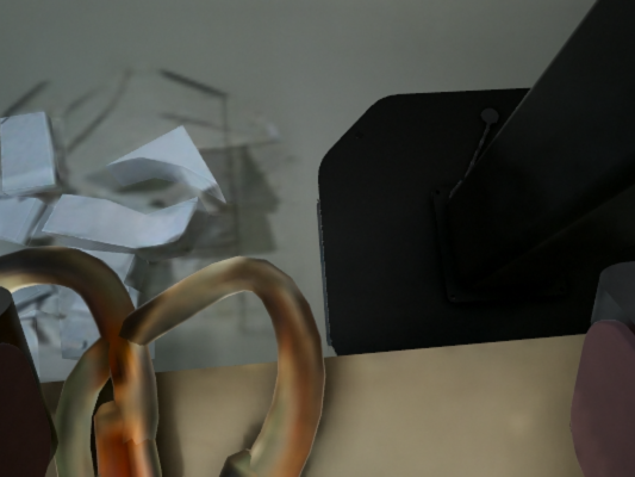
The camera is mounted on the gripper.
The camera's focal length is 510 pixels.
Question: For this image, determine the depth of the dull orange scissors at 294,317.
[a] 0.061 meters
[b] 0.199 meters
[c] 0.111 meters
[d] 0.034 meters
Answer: [c] 0.111 meters

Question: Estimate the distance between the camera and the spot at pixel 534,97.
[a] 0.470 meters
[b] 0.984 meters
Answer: [a] 0.470 meters

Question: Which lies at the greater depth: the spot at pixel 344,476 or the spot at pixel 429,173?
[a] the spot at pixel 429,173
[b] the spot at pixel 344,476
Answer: [a] the spot at pixel 429,173

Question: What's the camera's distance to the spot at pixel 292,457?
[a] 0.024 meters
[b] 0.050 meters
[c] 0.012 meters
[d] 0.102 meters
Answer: [d] 0.102 meters

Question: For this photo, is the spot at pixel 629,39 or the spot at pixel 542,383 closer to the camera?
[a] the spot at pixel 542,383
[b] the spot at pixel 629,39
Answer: [a] the spot at pixel 542,383

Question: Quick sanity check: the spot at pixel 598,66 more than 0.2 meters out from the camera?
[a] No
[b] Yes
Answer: [b] Yes

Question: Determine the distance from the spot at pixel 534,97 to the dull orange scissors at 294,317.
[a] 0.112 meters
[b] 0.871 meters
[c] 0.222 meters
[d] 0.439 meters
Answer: [d] 0.439 meters

